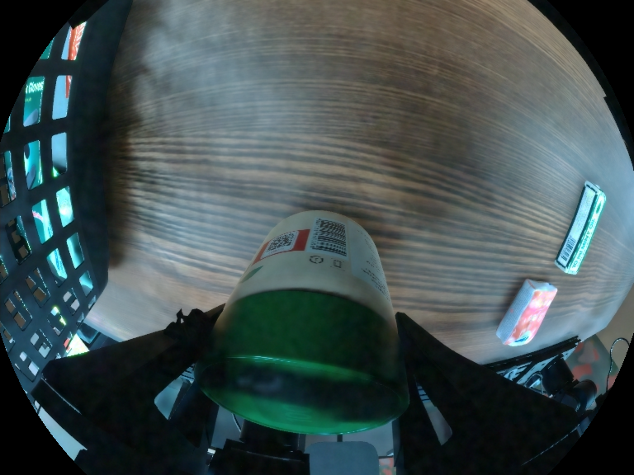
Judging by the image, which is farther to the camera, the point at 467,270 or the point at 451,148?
the point at 467,270

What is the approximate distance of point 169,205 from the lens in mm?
141

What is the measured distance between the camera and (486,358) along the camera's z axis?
22.3 cm

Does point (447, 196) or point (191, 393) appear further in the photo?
point (447, 196)

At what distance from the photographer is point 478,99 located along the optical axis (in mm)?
98

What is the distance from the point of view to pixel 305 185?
0.434 ft

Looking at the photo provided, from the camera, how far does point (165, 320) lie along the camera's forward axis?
204mm

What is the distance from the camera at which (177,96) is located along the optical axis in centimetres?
10.6

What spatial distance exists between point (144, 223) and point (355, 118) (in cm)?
17.5

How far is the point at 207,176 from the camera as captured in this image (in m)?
0.131

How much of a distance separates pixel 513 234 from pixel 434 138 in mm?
111

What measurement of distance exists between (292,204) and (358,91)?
7.7cm

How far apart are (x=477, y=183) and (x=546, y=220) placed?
3.92 inches

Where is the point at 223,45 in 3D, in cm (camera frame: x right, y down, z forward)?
(-5.5, -11.3, 9.2)

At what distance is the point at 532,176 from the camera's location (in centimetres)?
11.5

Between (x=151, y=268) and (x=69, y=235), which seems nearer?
(x=69, y=235)

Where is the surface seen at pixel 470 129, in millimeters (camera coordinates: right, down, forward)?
(96, -68, 108)
